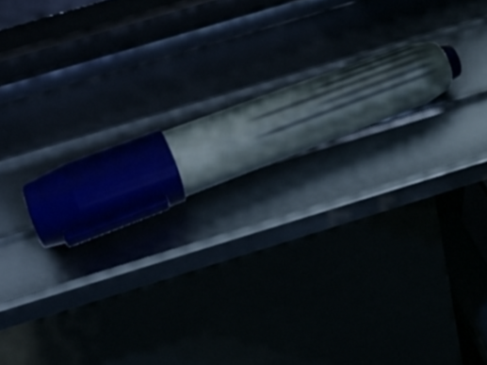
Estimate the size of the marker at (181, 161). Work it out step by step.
True span ≈ 12.2 cm
Edges: (31, 219), (458, 56)
Span in the image = √((458 − 31)² + (219 − 56)²) = 457 px
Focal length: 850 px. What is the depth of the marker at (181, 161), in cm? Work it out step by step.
Depth = focal length × true span ÷ span in the image = 850 × 12.2 ÷ 457 = 22.7 cm
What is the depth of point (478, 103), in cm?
24.1
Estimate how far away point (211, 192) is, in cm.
23.3
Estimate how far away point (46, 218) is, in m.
0.21
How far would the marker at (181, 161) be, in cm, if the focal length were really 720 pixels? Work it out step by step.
Depth = focal length × true span ÷ span in the image = 720 × 12.2 ÷ 457 = 19.2 cm
